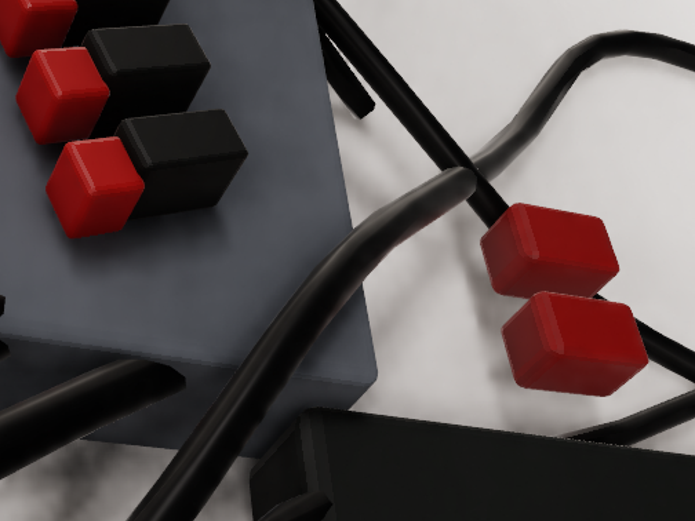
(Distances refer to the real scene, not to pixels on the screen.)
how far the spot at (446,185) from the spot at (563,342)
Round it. 3 centimetres.
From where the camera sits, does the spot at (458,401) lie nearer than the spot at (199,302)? No.
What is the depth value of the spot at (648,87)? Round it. 28 centimetres.
